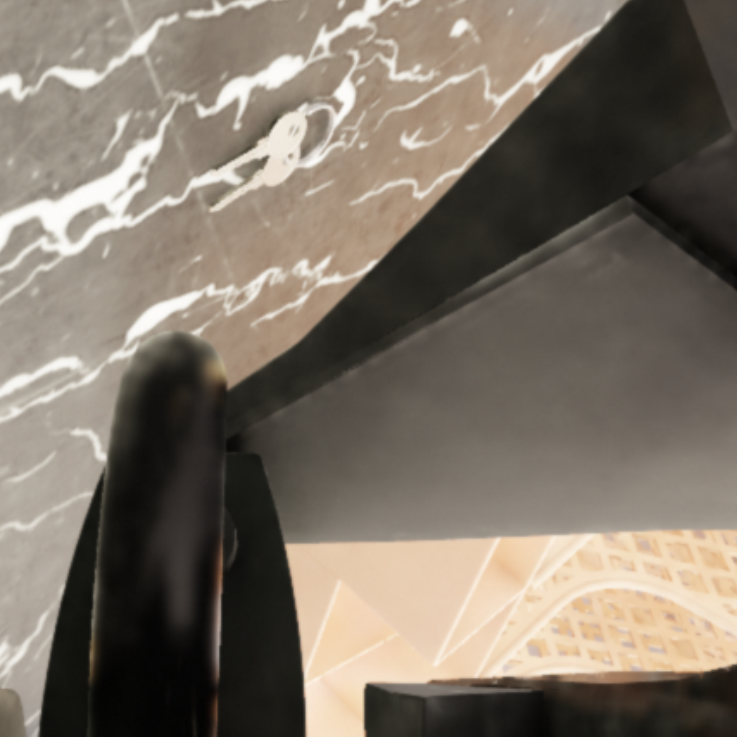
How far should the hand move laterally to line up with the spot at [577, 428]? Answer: 3.5 centimeters right.
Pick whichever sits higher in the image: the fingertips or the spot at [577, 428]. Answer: The spot at [577, 428].
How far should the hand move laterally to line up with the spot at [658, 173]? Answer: 3.6 centimeters right.
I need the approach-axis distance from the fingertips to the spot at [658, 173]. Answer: 2.6 centimeters.
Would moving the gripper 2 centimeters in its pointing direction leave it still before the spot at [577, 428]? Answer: Yes.
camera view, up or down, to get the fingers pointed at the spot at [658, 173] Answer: Up.
